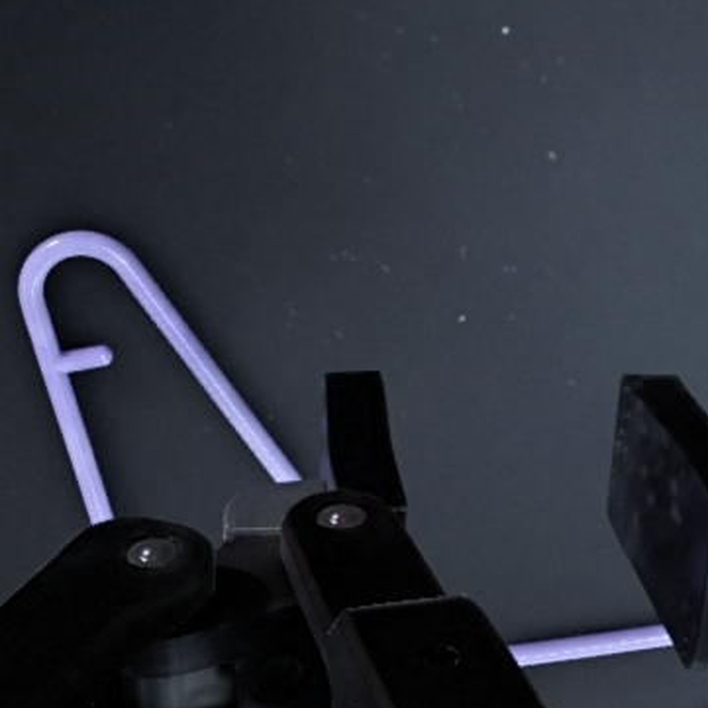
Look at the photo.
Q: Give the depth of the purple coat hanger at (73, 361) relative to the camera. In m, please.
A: About 0.374 m from the camera.
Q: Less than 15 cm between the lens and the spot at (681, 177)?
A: No
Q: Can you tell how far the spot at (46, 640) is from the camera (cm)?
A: Depth: 10.3 cm.
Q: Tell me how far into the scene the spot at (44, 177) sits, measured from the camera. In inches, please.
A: Estimated at 14.1 in.
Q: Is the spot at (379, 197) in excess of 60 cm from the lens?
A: No
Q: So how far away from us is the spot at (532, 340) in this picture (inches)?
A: Around 14.9 in.
